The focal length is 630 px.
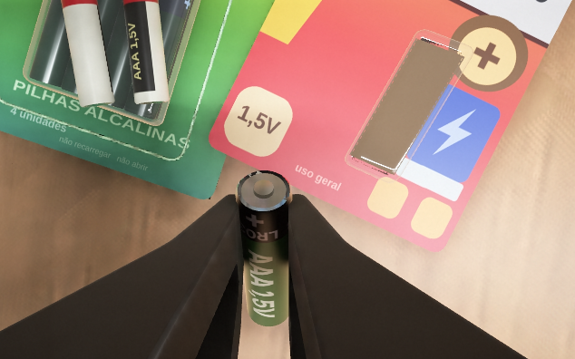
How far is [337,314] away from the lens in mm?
64

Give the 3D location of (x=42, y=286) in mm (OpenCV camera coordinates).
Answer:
(-83, 36, 215)

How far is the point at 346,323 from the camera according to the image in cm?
6.2

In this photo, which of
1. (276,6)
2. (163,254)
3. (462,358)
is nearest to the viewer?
(462,358)

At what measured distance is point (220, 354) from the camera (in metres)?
0.106

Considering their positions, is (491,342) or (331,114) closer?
(491,342)

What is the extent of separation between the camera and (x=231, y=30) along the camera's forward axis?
0.678 feet

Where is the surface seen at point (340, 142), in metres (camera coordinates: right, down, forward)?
(0.017, -0.012, 0.208)

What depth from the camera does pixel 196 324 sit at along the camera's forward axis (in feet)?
0.245

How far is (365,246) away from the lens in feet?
0.705

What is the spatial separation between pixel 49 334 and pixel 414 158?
16.3cm

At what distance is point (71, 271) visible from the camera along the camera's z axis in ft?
0.703

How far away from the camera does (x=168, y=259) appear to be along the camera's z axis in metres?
0.082

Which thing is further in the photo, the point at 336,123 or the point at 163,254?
the point at 336,123

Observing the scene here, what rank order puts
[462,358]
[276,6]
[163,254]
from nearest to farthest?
[462,358] → [163,254] → [276,6]

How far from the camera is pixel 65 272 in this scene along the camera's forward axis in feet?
0.703

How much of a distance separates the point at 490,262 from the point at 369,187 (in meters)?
0.050

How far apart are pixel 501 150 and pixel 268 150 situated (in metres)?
0.079

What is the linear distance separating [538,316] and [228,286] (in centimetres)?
14.4

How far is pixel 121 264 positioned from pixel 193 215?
0.097ft

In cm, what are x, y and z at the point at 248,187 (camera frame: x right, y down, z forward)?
(-0.7, 0.1, 11.4)
